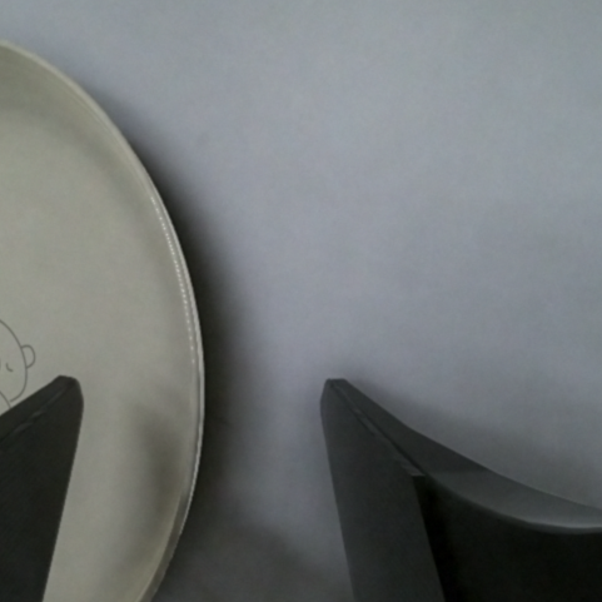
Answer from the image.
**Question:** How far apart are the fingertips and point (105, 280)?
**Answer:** It measures 5.6 cm.

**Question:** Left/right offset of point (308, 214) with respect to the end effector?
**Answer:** Approximately 2.6 cm to the right.

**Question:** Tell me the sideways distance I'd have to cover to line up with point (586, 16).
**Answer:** 8.0 cm to the right, more or less.

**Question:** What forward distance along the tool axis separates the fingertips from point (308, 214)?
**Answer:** Close to 3.9 cm.

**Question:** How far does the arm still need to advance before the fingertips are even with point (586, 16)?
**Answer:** It's 4.8 cm.

